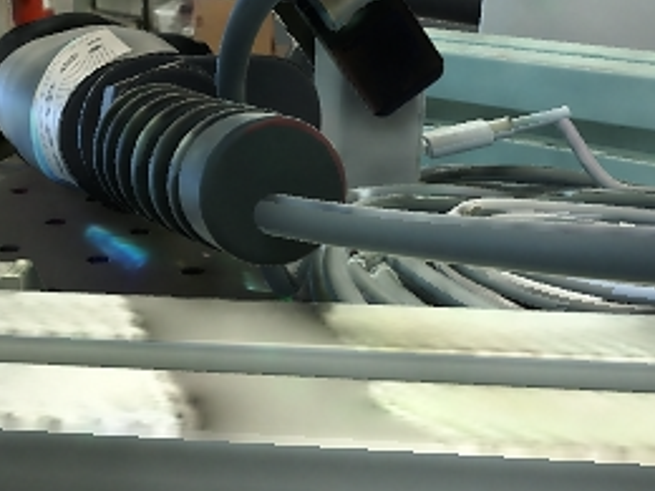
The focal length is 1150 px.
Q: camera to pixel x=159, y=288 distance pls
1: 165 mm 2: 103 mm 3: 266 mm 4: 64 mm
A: 3
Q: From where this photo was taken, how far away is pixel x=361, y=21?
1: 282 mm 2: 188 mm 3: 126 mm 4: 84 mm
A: 1
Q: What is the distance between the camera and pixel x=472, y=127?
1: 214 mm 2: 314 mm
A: 2
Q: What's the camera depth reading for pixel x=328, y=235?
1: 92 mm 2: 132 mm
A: 2
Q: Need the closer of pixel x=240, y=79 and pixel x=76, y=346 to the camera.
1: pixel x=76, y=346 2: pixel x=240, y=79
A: 1
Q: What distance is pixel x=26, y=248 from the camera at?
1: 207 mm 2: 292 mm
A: 2
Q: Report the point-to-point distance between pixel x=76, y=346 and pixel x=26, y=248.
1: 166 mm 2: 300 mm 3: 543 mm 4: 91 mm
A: 1
